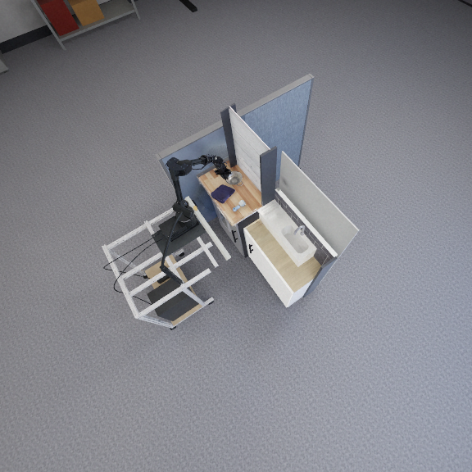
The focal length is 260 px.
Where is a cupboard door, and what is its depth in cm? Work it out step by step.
Pixel: (282, 289)
Opposite edges: (245, 239), (290, 300)
Span in pixels = √((290 − 245)² + (300 − 239)²) = 76 px
Physical span ≈ 46.5 cm
Distance = focal length × physical span / span in pixels = 260 × 46.5 / 76 = 159.1 cm
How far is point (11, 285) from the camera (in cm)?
201.0
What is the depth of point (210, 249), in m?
2.048
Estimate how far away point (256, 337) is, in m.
1.771
